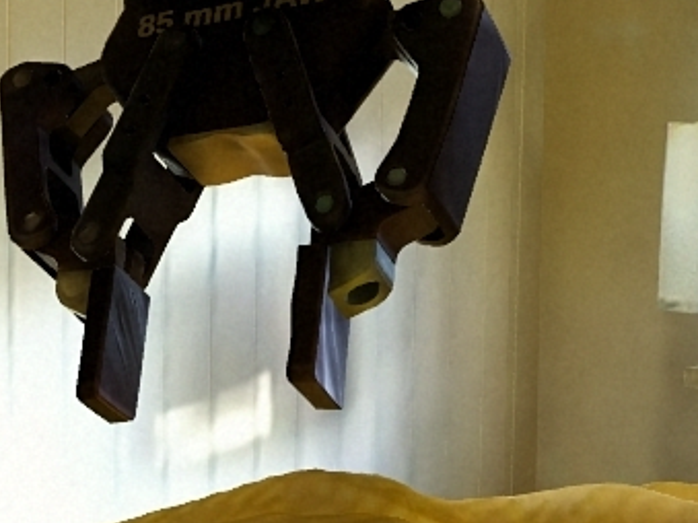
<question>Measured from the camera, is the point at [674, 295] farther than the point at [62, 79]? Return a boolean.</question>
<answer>true</answer>
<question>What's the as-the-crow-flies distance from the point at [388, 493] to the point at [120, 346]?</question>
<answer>about 23.2 centimeters</answer>
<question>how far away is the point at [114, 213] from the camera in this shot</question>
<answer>about 46.6 centimeters</answer>
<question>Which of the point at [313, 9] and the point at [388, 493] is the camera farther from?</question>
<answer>the point at [388, 493]</answer>
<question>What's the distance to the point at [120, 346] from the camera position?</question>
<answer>about 46.0 centimeters</answer>
